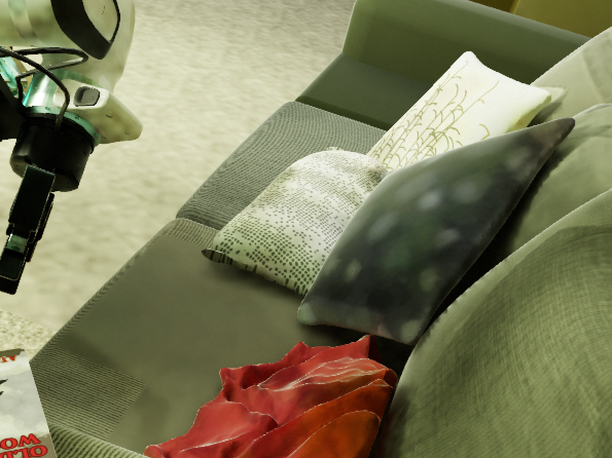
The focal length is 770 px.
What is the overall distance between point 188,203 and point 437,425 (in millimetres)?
953

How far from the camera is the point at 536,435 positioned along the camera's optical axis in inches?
31.43

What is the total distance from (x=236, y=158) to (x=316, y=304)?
0.685 m

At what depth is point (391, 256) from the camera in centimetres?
127.5

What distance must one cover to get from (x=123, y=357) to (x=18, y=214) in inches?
23.09

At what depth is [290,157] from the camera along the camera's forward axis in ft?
6.614

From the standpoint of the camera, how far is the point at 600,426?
2.389ft

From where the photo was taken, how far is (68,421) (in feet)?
3.631

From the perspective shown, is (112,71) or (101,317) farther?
(101,317)

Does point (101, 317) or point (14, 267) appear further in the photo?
point (101, 317)

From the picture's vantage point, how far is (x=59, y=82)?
662 millimetres

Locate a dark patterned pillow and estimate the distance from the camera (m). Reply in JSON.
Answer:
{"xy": [393, 287], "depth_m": 1.220}

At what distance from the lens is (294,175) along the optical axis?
1.728 m

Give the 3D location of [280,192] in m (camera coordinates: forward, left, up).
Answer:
(1.649, 0.057, 0.076)

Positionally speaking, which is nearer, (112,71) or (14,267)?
(14,267)

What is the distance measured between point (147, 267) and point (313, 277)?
322 mm

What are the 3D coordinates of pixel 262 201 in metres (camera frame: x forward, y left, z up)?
(1.617, 0.093, 0.056)

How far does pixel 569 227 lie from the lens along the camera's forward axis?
0.995 meters
